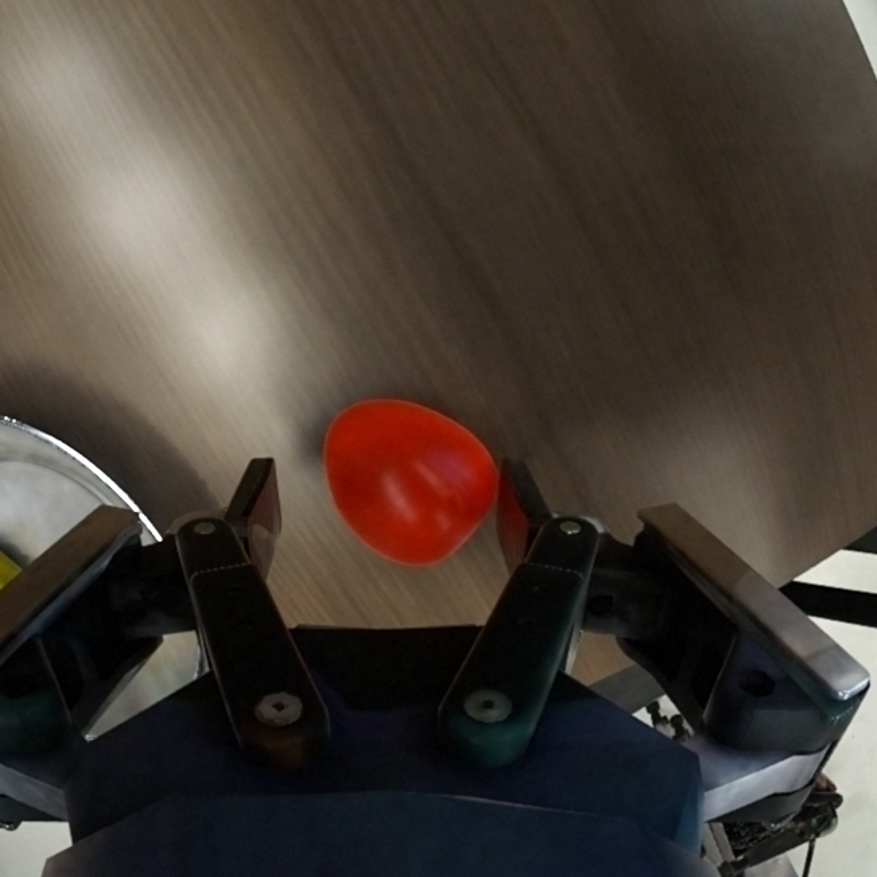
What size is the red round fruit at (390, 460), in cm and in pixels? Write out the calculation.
Real size ≈ 4.6 cm
Opposite edges: (342, 412), (467, 537)
Apparent size = √((467 − 342)² + (537 − 412)²) = 177 px
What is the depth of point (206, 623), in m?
0.09
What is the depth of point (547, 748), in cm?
7.1
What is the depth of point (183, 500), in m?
0.20
